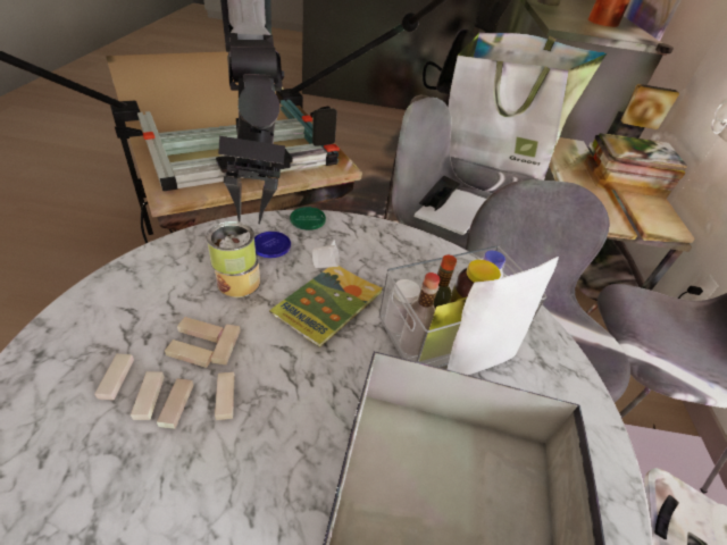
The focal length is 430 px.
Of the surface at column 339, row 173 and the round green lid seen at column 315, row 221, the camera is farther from the surface at column 339, row 173.
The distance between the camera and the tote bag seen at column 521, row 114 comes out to one hundred seventy-seven centimetres.
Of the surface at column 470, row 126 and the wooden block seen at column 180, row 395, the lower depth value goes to the wooden block seen at column 180, row 395.
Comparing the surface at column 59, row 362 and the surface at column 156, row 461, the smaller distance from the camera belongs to the surface at column 156, row 461.
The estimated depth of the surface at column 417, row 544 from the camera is fifty-six centimetres.
